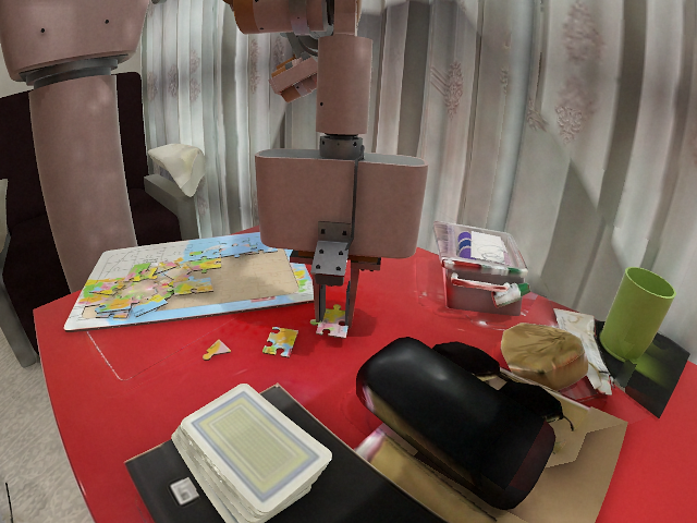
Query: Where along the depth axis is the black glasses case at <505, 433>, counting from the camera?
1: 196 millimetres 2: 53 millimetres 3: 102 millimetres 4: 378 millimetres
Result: 1: 196 millimetres
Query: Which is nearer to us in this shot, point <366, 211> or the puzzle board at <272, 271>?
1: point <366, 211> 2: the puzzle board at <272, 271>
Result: 1: point <366, 211>
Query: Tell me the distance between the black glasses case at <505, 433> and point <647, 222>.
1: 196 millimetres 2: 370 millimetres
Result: 2: 370 millimetres
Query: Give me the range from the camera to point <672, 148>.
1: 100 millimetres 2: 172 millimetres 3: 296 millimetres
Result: 3: 296 millimetres
